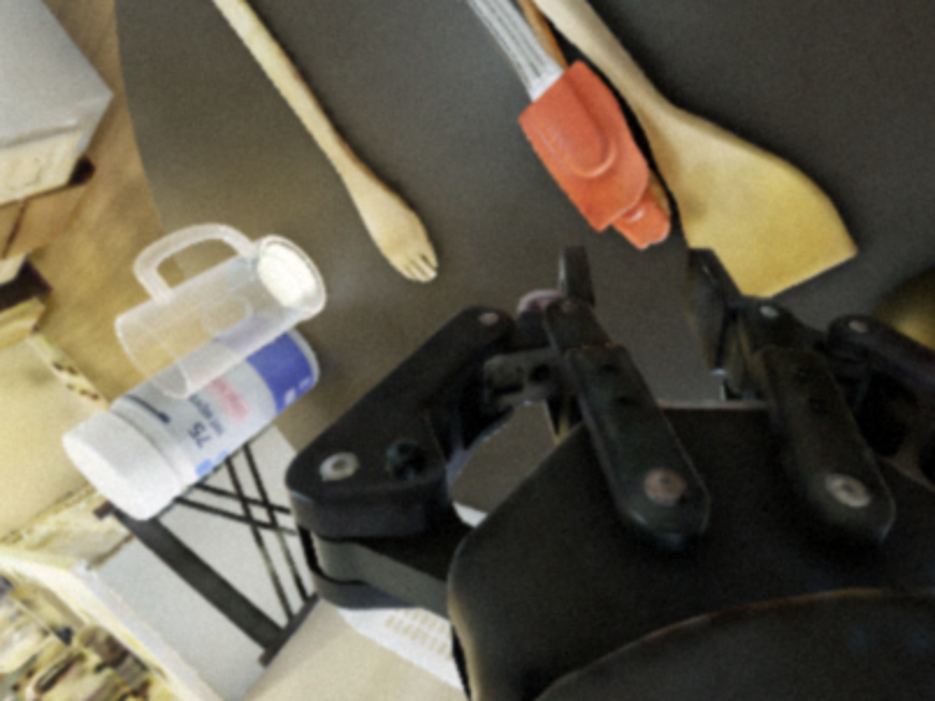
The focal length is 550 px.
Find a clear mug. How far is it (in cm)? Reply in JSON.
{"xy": [230, 328], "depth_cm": 47.5}
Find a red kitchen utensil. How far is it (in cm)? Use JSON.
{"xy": [583, 135], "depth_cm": 31.2}
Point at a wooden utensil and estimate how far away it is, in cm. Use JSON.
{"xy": [725, 200], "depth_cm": 32.1}
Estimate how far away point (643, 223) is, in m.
0.335
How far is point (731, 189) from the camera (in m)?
0.316
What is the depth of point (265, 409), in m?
0.585
